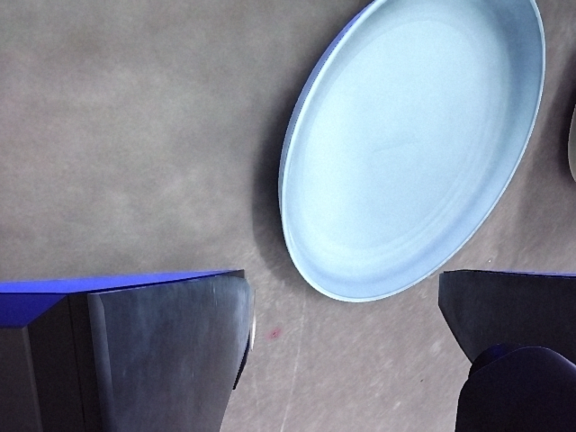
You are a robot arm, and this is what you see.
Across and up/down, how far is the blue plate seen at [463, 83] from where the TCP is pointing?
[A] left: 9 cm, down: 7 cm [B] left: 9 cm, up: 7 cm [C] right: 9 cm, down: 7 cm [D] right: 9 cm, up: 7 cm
D
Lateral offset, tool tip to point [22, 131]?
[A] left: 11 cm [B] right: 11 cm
A
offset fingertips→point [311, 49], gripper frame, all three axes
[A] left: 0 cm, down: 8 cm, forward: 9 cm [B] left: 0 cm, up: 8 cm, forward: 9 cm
B
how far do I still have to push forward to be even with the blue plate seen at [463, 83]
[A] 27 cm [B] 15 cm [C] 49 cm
B
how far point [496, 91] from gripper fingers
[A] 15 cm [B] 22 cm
B
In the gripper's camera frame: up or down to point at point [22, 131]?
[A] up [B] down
A
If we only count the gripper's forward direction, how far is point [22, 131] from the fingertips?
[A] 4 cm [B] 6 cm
A
